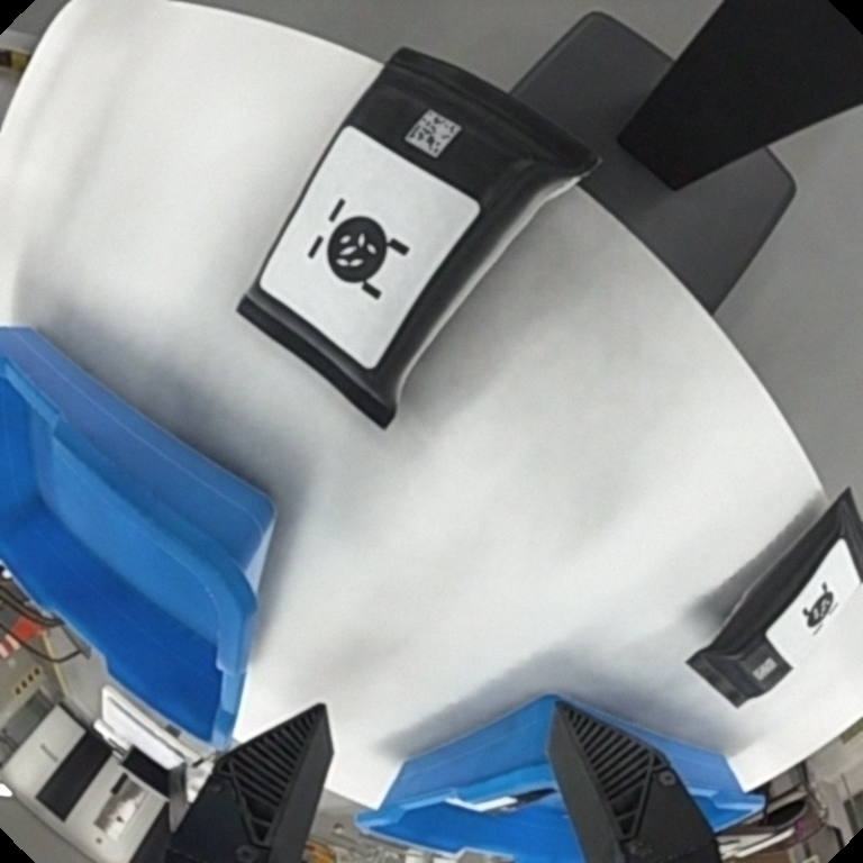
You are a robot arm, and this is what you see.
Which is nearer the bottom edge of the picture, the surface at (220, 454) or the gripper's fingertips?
the gripper's fingertips
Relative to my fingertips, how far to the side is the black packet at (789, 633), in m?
right by 0.183 m
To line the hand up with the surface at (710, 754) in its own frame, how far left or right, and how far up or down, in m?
right by 0.255 m; down by 0.195 m
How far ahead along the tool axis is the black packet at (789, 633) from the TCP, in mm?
7 mm
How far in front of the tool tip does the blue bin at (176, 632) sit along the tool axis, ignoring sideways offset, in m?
0.136 m
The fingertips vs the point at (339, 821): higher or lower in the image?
higher
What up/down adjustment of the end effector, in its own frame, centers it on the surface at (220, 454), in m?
up by 0.091 m
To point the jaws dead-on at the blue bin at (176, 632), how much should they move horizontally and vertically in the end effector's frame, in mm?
left by 217 mm; down by 66 mm
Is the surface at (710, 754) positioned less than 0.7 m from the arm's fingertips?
yes
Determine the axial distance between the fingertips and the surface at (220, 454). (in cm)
7.5 cm
